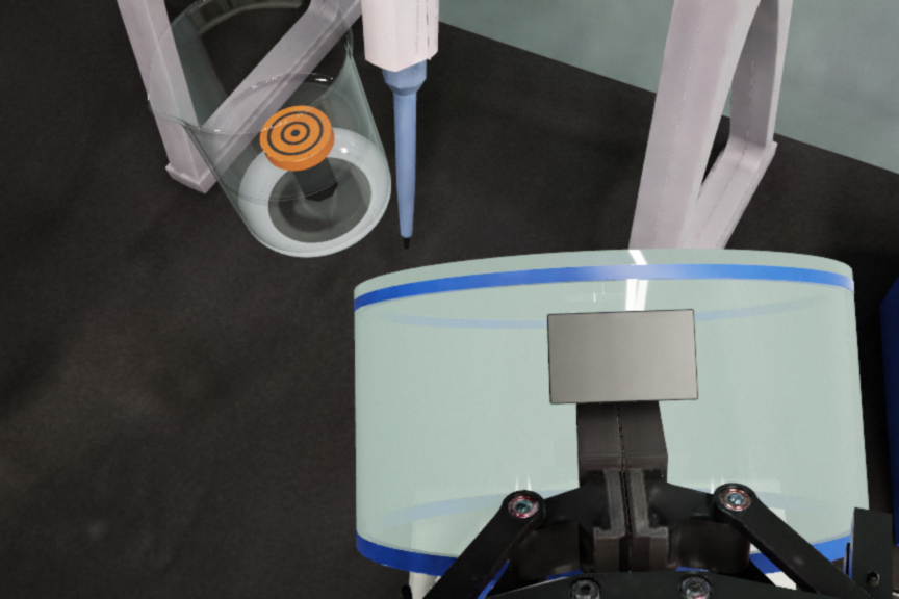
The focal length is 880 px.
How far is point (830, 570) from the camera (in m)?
0.13
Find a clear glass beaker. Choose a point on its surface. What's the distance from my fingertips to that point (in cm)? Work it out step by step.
Where the fingertips would meet: pixel (615, 419), depth ≈ 17.7 cm
Clear glass beaker: pixel (271, 118), depth ≈ 46.3 cm
Ahead = object depth − fingertip depth = 46.3 − 17.7 = 28.6 cm
Right of the fingertips ≈ -15.5 cm
Down from the fingertips ≈ -12.1 cm
Total distance = √(ahead² + right² + down²) = √(28.6² + (-15.5)² + (-12.1)²) = 34.7 cm
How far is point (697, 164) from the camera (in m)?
0.32
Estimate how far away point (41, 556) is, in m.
0.42
